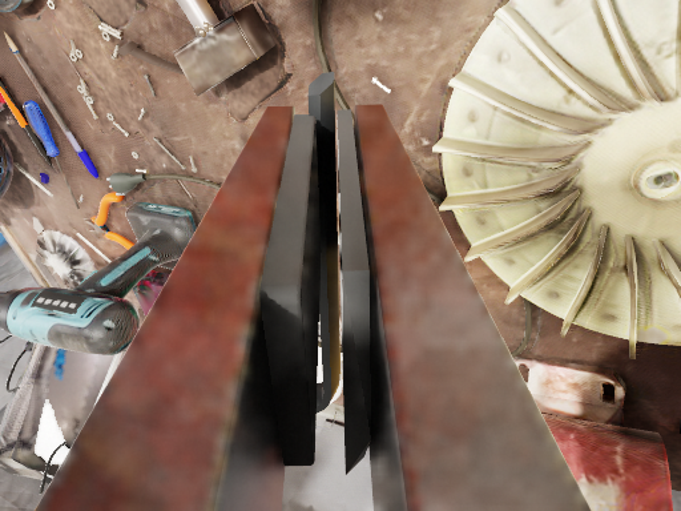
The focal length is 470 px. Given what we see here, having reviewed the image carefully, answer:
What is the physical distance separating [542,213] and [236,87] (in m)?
0.257

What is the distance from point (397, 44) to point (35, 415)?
0.698m

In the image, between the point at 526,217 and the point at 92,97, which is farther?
the point at 92,97

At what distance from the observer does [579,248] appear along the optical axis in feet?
1.060

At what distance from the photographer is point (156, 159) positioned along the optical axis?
473 millimetres

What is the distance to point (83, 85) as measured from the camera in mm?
445

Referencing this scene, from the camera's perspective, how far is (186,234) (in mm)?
493

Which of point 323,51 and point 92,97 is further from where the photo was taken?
point 92,97

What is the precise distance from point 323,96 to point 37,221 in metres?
0.696

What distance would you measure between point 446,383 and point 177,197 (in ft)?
1.662

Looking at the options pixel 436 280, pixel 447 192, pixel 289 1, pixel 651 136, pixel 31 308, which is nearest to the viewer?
pixel 436 280

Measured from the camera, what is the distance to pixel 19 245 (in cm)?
69.6

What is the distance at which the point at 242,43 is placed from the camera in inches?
12.77

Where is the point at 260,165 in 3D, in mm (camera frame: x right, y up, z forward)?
(-9, 10, 50)

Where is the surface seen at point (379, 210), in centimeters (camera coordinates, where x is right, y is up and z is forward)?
(0.4, 0.4, 4.2)

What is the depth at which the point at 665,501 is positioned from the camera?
32.6 centimetres

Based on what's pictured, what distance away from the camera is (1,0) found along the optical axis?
41.7 centimetres
